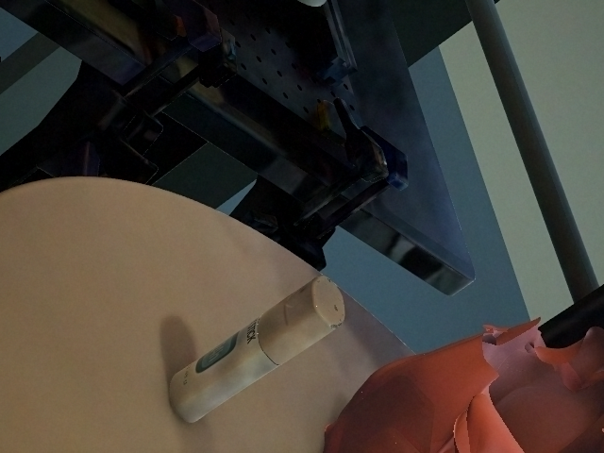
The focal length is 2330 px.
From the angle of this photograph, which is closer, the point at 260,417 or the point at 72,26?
the point at 260,417

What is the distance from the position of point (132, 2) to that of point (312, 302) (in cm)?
41.4

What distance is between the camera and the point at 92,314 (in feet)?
4.649

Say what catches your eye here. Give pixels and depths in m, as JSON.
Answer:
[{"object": "white cylindrical container", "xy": [223, 383], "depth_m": 1.416}]

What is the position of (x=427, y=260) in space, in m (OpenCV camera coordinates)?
(0.104, 0.029, 1.939)

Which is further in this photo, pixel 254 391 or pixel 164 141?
pixel 164 141

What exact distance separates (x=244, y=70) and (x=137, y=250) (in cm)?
33.6

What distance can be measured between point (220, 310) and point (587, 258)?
1166 mm

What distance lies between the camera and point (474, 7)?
293.0 centimetres

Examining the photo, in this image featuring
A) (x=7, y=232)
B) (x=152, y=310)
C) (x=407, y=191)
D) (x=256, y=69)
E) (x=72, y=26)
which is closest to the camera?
(x=7, y=232)

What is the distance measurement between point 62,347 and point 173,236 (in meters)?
0.214

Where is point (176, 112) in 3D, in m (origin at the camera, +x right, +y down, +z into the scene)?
(-0.094, -0.085, 1.748)

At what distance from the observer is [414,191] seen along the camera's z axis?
1.987 meters

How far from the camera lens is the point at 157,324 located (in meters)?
1.477

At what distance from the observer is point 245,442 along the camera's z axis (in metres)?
1.485

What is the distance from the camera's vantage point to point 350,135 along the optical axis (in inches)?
72.66

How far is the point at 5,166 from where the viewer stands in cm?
192.7

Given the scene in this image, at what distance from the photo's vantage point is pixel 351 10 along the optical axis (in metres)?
2.121
